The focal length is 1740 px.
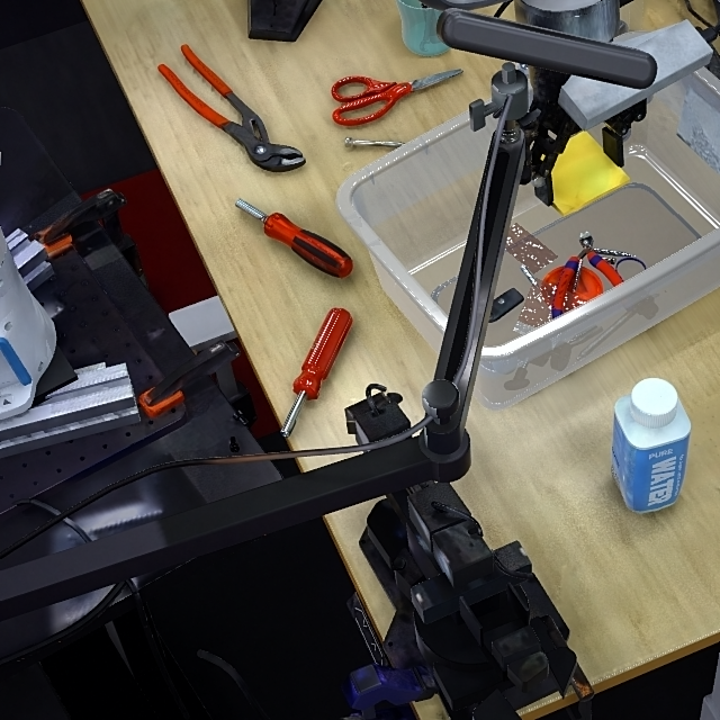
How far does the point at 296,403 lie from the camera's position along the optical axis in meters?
1.69

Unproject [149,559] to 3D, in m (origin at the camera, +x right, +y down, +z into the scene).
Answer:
(-0.145, 0.137, 1.190)

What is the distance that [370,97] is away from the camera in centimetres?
194.6

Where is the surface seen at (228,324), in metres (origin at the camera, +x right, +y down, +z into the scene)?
(-0.208, -0.056, 2.757)

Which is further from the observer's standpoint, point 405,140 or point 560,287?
point 405,140

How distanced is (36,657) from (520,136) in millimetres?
664

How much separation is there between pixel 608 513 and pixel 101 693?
0.95m

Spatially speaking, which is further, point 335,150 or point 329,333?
point 335,150

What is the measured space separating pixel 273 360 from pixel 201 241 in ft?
0.60

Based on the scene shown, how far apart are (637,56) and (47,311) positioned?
764 millimetres

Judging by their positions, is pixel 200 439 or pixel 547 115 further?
pixel 200 439

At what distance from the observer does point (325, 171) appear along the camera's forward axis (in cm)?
189.8

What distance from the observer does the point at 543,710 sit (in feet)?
4.94

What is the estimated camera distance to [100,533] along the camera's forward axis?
5.449ft

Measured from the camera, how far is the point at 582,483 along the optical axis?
1631mm

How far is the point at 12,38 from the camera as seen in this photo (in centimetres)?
325.1

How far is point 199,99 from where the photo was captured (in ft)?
6.46
